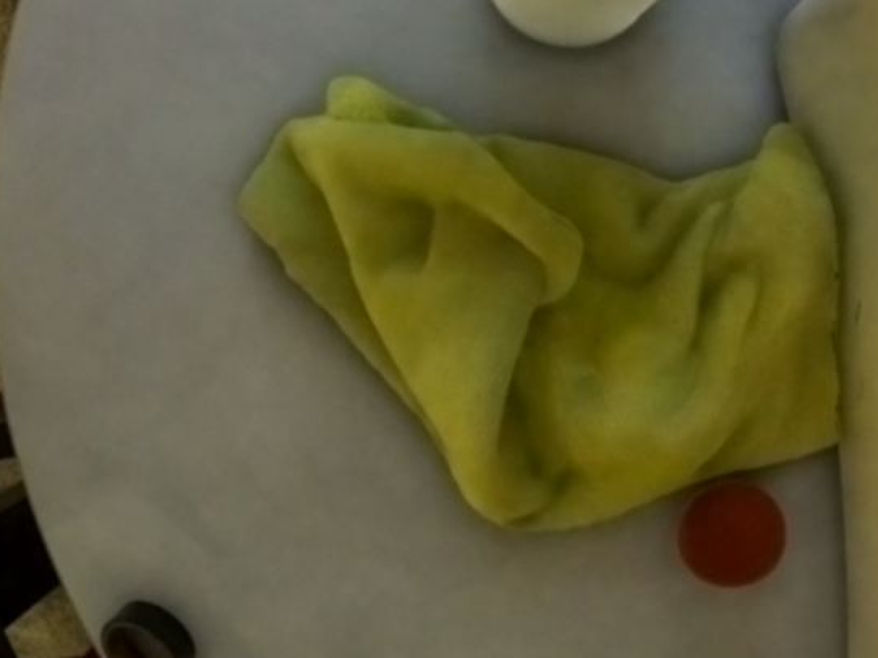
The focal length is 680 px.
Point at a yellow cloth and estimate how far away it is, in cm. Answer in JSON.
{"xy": [535, 318], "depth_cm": 23.1}
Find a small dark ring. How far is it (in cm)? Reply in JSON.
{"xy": [170, 640], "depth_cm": 26.5}
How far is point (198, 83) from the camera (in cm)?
26.5
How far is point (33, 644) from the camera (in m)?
1.083
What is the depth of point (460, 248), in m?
0.213
